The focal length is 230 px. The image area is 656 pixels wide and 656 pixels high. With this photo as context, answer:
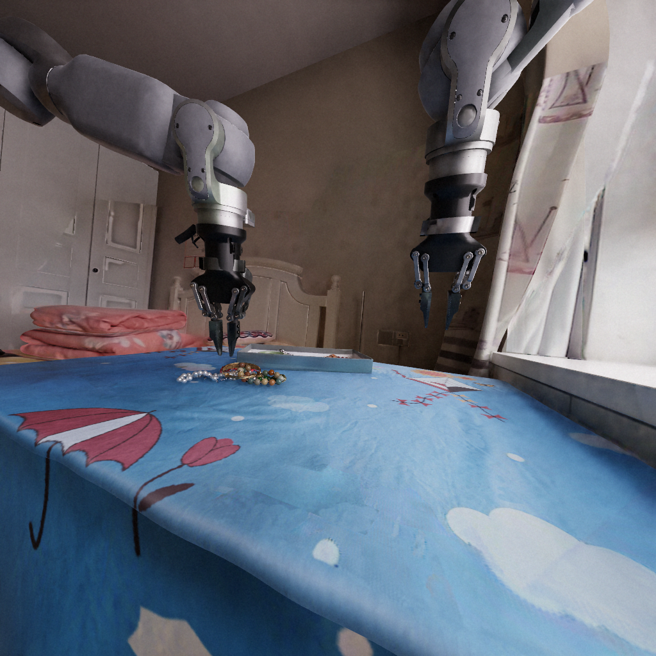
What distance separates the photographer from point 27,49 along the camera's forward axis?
32.3 centimetres

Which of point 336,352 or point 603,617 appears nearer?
point 603,617

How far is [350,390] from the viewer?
0.38 m

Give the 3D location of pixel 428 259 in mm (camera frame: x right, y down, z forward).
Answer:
(140, -96, 320)

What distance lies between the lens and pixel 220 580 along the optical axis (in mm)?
116

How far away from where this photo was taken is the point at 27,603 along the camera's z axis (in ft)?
0.57

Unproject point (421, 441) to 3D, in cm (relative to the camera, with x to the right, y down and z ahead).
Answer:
(9.2, 11.2, 22.7)

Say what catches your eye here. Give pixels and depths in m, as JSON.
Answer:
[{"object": "quilt", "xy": [47, 314], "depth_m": 1.100}, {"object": "shallow tray box", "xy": [314, 364], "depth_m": 0.506}]

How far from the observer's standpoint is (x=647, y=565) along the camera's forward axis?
0.12m

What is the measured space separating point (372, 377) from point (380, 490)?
344 mm

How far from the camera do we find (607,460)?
216mm

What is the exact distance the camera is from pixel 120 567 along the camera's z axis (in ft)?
0.48

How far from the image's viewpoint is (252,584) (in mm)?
109

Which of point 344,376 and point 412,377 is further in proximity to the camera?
point 412,377

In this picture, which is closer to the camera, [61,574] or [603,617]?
[603,617]

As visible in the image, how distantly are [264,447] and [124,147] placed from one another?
43.5 cm

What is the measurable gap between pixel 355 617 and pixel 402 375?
47.6cm

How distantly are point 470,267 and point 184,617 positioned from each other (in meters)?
0.40
